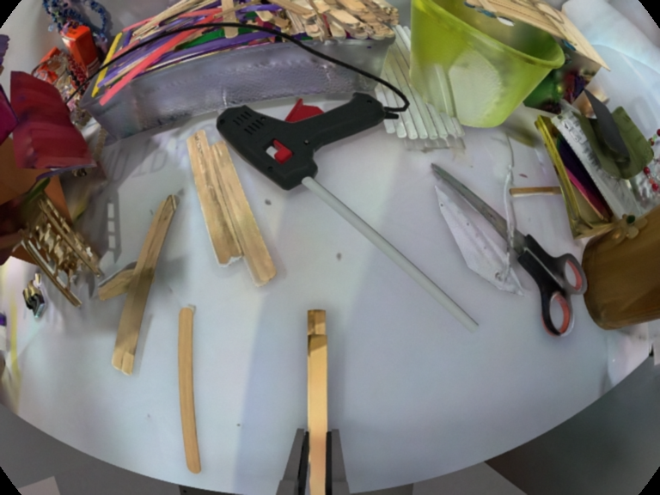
Question: Is the black hot glue gun at [263, 135] less than 29 cm from where the fingers end?
a: No
b: Yes
Answer: b

